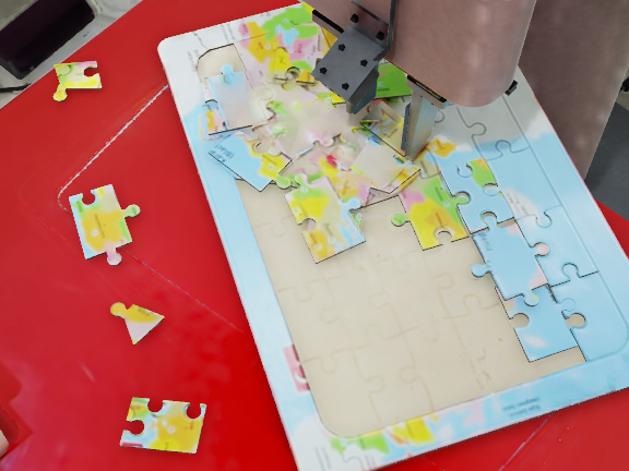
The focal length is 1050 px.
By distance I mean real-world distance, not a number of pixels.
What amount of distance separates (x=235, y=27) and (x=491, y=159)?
19.7cm

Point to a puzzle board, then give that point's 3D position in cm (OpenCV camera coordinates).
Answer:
(389, 326), at (4.2, 5.2, 59.6)

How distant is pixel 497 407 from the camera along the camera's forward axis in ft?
1.866

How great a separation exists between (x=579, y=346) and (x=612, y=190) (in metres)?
0.691

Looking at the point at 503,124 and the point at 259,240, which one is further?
the point at 503,124

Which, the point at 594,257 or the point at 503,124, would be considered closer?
the point at 594,257

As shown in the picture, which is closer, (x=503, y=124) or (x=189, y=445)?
(x=189, y=445)

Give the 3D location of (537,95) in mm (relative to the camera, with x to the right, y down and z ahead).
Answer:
(190, -119, 895)

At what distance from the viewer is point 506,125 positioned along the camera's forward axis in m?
0.667

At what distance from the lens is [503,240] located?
622 mm

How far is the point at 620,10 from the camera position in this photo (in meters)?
0.817

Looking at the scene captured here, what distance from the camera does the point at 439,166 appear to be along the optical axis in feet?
2.136

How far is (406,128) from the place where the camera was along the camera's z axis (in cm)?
62.5

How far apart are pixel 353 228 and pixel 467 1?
17.8 cm

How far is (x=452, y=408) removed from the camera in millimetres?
568

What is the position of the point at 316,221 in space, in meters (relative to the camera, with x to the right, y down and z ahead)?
(0.001, -0.008, 0.626)

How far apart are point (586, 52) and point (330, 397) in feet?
1.382

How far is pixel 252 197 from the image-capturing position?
2.104 feet
